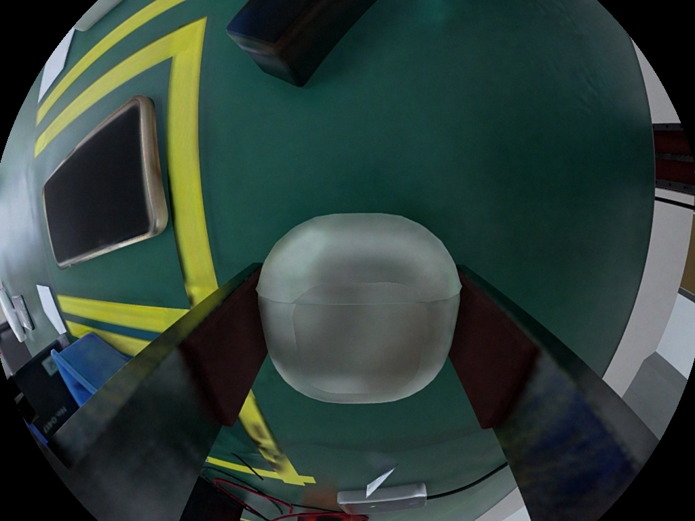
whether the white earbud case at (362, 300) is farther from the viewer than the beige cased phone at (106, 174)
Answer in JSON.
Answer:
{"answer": false}
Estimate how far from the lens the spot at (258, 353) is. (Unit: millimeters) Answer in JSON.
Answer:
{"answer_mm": 61}
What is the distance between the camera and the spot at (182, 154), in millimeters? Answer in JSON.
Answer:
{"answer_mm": 100}
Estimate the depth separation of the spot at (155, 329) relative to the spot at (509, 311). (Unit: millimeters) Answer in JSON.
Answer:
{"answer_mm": 93}
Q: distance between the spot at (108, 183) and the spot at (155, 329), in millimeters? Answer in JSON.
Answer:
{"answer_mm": 103}
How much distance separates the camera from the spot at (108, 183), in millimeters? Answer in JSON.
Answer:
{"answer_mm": 94}
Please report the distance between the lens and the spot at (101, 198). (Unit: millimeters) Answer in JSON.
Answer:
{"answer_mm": 96}
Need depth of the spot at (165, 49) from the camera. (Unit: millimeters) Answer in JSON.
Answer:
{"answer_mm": 79}
